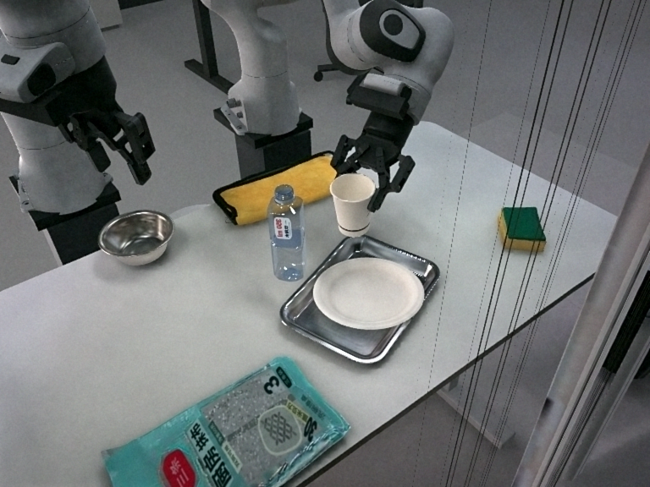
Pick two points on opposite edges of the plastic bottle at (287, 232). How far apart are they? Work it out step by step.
Physical size ~ 5.8 cm
Edges: (269, 234), (304, 232)
Size in pixels = sqrt((304 - 269)**2 + (234 - 232)**2) = 35 px
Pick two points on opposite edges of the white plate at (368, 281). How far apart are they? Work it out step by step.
Physical size ~ 18.1 cm
Edges: (313, 293), (424, 293)
Size in pixels = 424 - 313 = 111 px
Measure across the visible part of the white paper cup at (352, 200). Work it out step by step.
Physical size ~ 10.6 cm
Edges: (352, 173), (352, 236)
Size in pixels = 236 - 173 = 63 px
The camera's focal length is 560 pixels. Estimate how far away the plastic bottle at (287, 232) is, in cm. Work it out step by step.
Distance from the camera = focal length * physical size / size in pixels = 560 * 5.8 / 35 = 92.8 cm
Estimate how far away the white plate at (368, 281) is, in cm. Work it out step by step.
Distance from the camera = focal length * physical size / size in pixels = 560 * 18.1 / 111 = 91.3 cm
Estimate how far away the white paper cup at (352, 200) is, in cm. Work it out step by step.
Distance from the camera = focal length * physical size / size in pixels = 560 * 10.6 / 63 = 94.2 cm
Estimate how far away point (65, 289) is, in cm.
96.7
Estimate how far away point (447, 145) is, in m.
1.312
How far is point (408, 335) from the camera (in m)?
0.871
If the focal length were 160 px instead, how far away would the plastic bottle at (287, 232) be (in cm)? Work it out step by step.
Distance from the camera = focal length * physical size / size in pixels = 160 * 5.8 / 35 = 26.5 cm
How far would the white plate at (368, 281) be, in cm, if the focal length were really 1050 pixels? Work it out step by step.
Distance from the camera = focal length * physical size / size in pixels = 1050 * 18.1 / 111 = 171.2 cm
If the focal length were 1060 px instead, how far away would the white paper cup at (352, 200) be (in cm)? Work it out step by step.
Distance from the camera = focal length * physical size / size in pixels = 1060 * 10.6 / 63 = 178.3 cm
